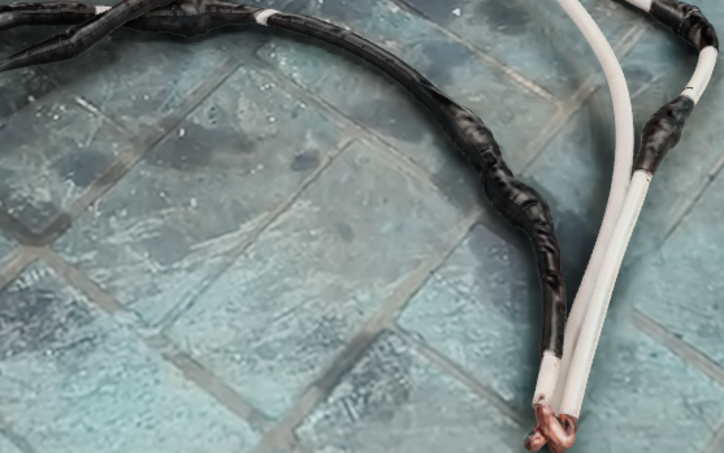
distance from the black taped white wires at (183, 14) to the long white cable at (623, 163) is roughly 14 cm
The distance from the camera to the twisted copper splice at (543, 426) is 37 cm.
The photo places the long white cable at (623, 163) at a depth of 41 cm.
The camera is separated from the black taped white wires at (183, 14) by 43 cm.
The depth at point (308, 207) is 41 cm.
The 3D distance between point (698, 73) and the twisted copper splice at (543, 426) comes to 12 cm.
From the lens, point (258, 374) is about 39 cm away.
